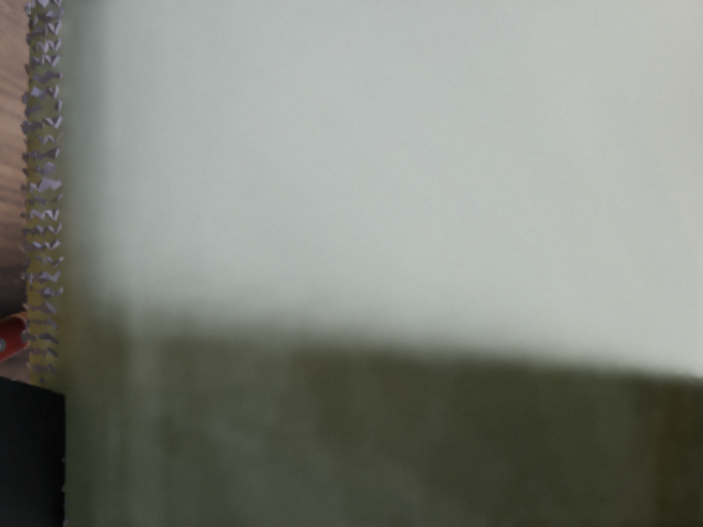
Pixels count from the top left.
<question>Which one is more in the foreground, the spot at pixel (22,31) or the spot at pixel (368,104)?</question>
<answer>the spot at pixel (368,104)</answer>
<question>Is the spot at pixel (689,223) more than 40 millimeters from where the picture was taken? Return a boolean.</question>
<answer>true</answer>
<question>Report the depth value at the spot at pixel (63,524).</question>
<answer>71 millimeters</answer>
